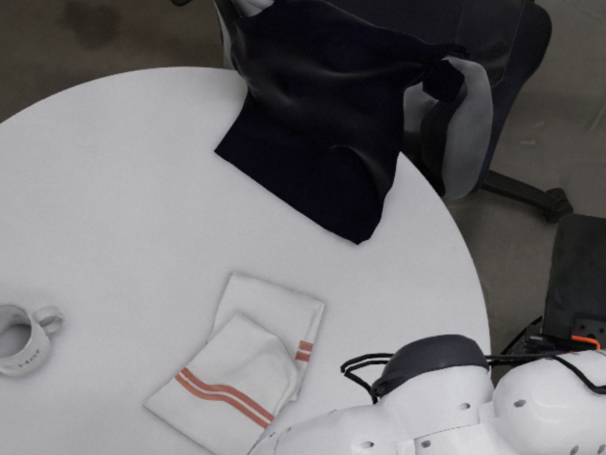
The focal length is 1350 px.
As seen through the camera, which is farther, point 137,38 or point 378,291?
point 137,38

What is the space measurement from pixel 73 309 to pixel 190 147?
0.30 m

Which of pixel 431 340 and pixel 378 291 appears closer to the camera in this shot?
pixel 431 340

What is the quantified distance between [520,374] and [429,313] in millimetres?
629

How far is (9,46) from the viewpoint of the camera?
9.683 feet

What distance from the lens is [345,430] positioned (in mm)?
1322

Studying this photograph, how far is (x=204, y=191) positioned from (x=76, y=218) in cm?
19.5

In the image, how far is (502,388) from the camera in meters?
1.32

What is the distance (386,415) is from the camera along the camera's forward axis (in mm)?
1349

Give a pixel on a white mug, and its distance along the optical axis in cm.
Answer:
(18, 351), 192.7 cm

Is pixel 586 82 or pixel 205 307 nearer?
pixel 205 307

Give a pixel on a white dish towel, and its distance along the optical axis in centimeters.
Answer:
[245, 352], 188.2 centimeters

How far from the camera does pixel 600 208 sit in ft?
9.11

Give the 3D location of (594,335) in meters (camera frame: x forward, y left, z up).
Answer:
(1.825, -0.395, -0.147)

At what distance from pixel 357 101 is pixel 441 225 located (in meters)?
0.26

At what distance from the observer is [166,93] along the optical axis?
6.800ft

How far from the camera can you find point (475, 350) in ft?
4.51

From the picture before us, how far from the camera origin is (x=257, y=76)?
74.82 inches

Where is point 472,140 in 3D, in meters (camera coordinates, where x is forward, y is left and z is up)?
(2.113, -0.266, 0.137)
